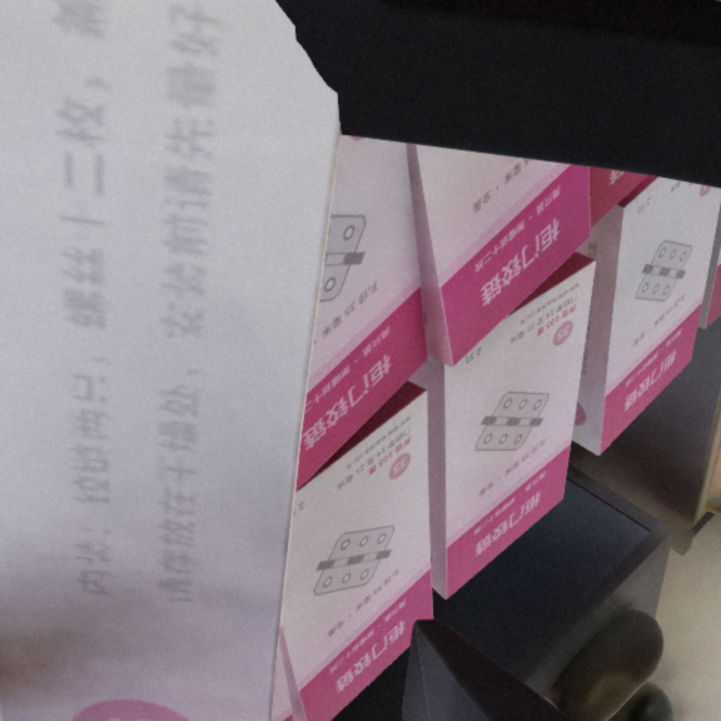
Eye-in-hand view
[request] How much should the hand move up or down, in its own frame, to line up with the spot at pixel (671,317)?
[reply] down: 9.0 cm
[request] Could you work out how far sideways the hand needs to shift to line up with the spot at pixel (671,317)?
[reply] right: 18.7 cm
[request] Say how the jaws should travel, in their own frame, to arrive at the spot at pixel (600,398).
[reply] right: 15.7 cm; down: 11.4 cm; forward: 27.4 cm
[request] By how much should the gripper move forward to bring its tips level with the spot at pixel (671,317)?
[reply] roughly 29.3 cm
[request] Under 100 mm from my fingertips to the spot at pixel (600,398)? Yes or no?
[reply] no
